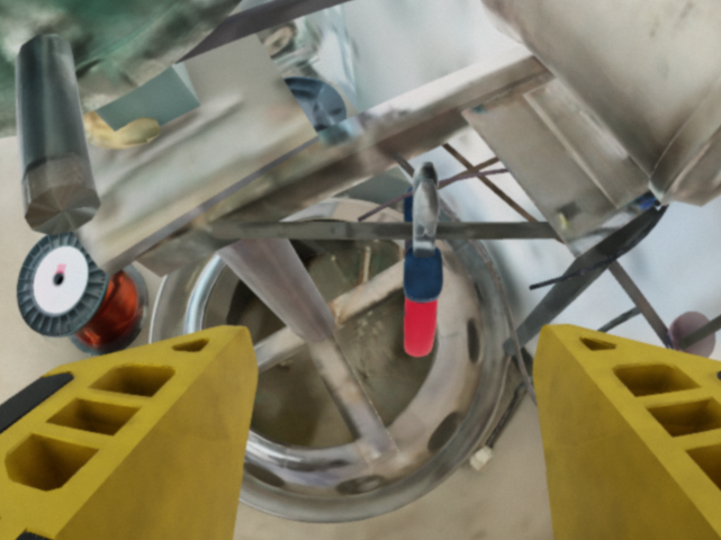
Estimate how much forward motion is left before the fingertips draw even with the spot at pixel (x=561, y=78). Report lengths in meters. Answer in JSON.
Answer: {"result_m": 0.165}
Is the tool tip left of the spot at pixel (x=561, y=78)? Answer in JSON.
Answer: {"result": true}
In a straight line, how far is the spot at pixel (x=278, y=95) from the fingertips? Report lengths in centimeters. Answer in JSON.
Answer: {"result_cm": 23.3}
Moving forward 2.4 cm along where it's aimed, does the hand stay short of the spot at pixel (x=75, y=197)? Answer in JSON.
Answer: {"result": true}
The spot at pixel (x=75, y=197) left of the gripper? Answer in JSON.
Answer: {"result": true}
